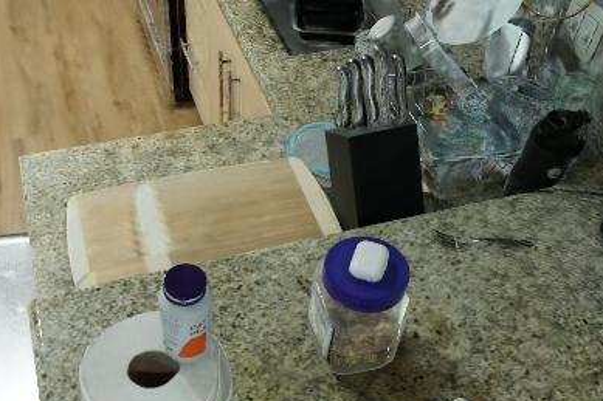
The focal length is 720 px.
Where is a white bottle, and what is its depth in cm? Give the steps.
Pixel: (194, 338)
Opposite edges: (161, 322), (212, 322)
Size in the image = 212 - 161 = 51 px
True size ≈ 4.7 cm
Distance from the camera = focal length · true size / size in the image = 720 · 4.7 / 51 = 66.4 cm
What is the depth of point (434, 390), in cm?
101.0
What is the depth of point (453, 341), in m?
1.07
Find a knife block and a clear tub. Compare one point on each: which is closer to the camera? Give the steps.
Knife block: at (372, 158), depth ≈ 123.8 cm
Clear tub: at (369, 333), depth ≈ 93.9 cm
Comparison: 93.9 < 123.8
Closer to the camera: clear tub
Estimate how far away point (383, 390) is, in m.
1.01
